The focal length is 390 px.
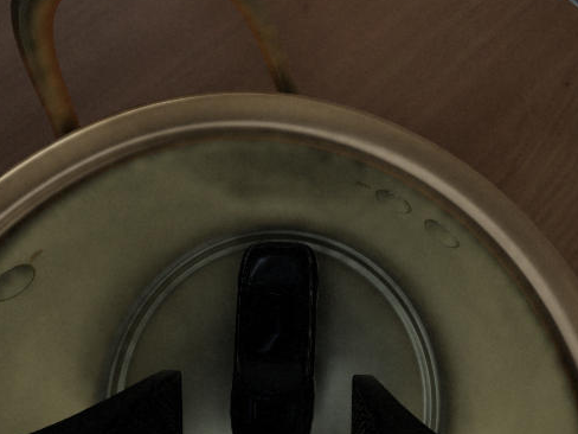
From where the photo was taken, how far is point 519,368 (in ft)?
0.31

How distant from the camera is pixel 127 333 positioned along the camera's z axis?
5.87 inches

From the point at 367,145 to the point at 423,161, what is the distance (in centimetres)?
1.3

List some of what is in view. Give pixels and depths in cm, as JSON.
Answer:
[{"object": "black toy car", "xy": [283, 292], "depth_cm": 12.3}]

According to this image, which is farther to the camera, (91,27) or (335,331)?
(91,27)

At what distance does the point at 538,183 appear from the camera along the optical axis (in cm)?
15.1

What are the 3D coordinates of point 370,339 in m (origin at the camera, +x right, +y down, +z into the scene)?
(0.031, 0.046, 0.142)

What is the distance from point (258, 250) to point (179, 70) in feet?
0.30

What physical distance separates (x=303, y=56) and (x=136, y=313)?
12.4 cm

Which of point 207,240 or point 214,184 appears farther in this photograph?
point 207,240

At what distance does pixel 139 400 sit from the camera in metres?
0.09

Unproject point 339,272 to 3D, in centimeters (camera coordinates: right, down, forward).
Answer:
(2.0, 2.1, 14.8)

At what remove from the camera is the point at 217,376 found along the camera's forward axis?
0.471ft

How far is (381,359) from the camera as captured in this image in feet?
0.46

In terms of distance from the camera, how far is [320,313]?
145 millimetres

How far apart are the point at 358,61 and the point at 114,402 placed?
5.91 inches

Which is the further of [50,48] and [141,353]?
[141,353]

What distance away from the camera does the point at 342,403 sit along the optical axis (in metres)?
0.14
